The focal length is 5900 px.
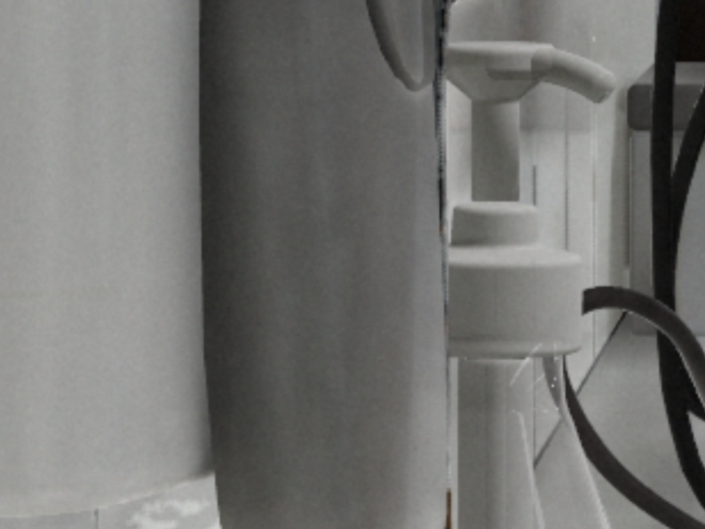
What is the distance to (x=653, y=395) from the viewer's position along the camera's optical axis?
2.643m

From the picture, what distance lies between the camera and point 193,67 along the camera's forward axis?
0.541 meters

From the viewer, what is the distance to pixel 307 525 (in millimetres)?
545

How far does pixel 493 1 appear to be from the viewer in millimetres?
2110

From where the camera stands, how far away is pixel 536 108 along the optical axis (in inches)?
92.09

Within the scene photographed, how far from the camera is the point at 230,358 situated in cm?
54.4

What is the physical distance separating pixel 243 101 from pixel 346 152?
0.040 feet

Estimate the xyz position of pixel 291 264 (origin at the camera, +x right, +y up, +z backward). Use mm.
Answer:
(-6, 0, -543)

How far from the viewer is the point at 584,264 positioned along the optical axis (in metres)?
2.669

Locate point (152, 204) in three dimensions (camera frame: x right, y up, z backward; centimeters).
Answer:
(-1.8, 0.5, -53.3)

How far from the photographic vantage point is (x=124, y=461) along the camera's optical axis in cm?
53.0

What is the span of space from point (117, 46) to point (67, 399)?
32 mm

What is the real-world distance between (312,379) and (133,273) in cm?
2.3

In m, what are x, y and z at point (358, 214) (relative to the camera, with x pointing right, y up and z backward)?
(0.001, 0.005, -0.550)

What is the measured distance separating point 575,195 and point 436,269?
2012 millimetres

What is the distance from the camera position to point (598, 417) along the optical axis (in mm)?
2549
